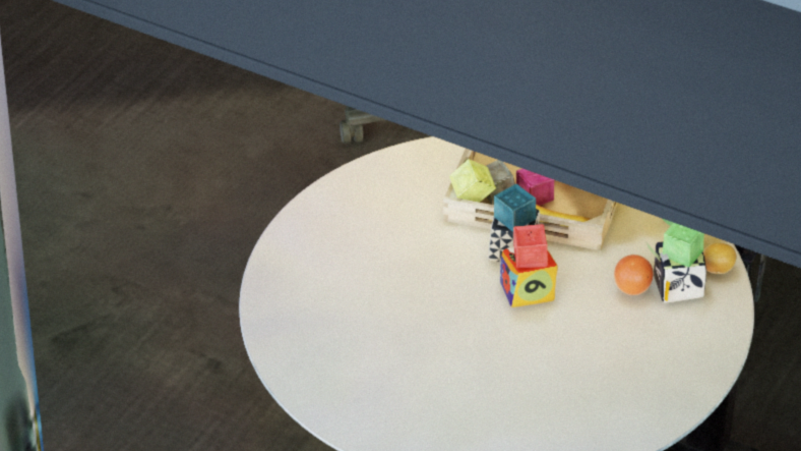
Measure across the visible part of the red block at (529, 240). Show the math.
Physical size ≈ 7.5 cm
Edge pixels: (528, 225), (532, 267)
Size in the image = √((532 - 528)² + (267 - 225)²) = 42 px
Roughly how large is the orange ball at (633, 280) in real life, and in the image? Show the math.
Physical size ≈ 7.1 cm
Edge pixels: (633, 254), (633, 295)
Size in the image = 295 - 254 = 41 px
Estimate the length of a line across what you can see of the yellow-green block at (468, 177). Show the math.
Physical size ≈ 7.4 cm
Edge pixels: (459, 166), (485, 197)
Size in the image = √((485 - 459)² + (197 - 166)²) = 40 px
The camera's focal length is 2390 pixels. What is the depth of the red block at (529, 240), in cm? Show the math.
Depth = focal length · physical size / size in the image = 2390 · 7.5 / 42 = 426.8 cm
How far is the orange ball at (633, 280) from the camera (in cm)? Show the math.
Depth = focal length · physical size / size in the image = 2390 · 7.1 / 41 = 413.9 cm
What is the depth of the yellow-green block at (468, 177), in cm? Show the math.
Depth = focal length · physical size / size in the image = 2390 · 7.4 / 40 = 442.1 cm
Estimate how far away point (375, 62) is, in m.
2.915
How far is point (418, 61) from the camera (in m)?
2.878
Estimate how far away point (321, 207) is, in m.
4.432
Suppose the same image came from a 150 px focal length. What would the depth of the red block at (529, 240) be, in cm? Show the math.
Depth = focal length · physical size / size in the image = 150 · 7.5 / 42 = 26.8 cm
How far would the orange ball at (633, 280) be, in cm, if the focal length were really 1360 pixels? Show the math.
Depth = focal length · physical size / size in the image = 1360 · 7.1 / 41 = 235.5 cm
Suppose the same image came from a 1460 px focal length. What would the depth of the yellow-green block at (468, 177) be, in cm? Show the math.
Depth = focal length · physical size / size in the image = 1460 · 7.4 / 40 = 270.1 cm
